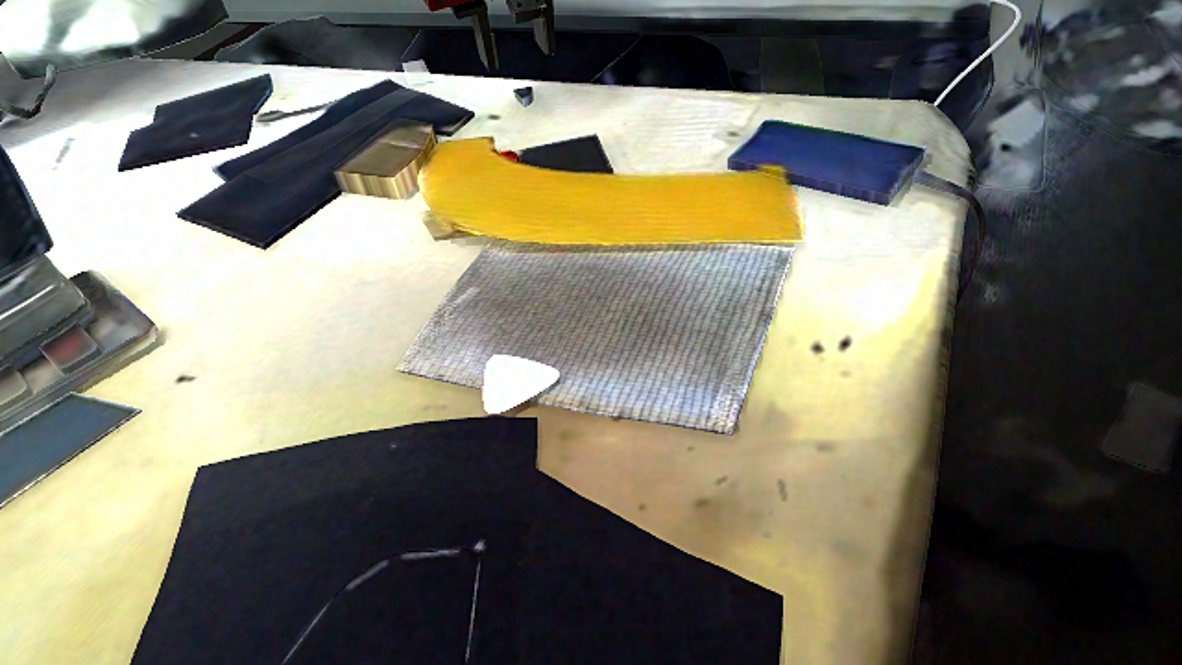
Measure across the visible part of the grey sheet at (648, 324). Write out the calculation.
Physical span ≈ 21.4 cm
Edge pixels: (447, 293), (762, 342)
Apparent span = √((762 − 447)² + (342 − 293)²) = 319 px
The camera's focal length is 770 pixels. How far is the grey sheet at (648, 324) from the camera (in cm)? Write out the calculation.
Distance from the camera = focal length × physical span / apparent span = 770 × 21.4 / 319 = 51.7 cm
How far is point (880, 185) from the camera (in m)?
0.542
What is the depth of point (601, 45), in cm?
146.9
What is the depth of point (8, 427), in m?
0.481
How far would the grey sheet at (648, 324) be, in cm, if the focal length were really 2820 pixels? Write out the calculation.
Distance from the camera = focal length × physical span / apparent span = 2820 × 21.4 / 319 = 189.2 cm
